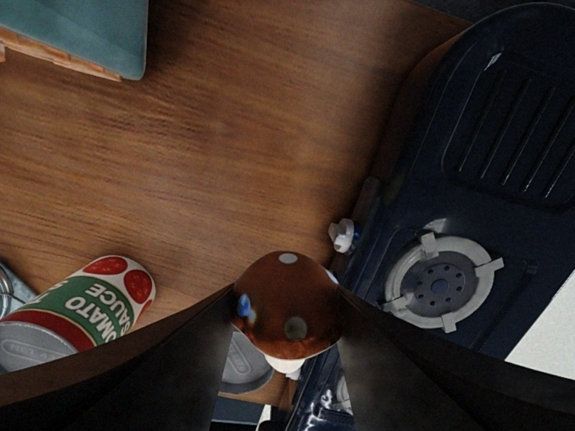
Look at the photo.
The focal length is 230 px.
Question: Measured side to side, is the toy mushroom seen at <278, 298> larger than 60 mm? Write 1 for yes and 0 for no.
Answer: 0

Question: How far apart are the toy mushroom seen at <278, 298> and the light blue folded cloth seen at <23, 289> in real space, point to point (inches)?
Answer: Around 11.0 in.

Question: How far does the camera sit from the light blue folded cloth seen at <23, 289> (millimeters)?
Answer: Around 216 mm.

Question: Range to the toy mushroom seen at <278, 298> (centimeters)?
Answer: Around 8.4 cm.

